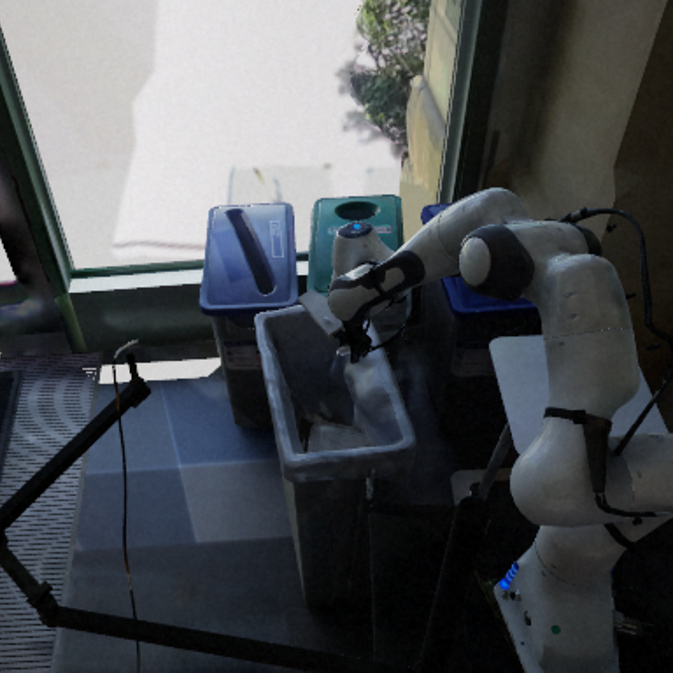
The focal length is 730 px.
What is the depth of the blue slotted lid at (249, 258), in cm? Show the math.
True span ~ 28.4 cm
Endpoints: (203, 261), (296, 256)
Span in the image = sqrt((296 - 203)**2 + (261 - 256)**2) = 93 px
Distance = focal length * true span / span in the image = 730 * 28.4 / 93 = 222.9 cm
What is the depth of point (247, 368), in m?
2.31
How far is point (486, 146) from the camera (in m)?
2.27
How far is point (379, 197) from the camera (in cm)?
236.3
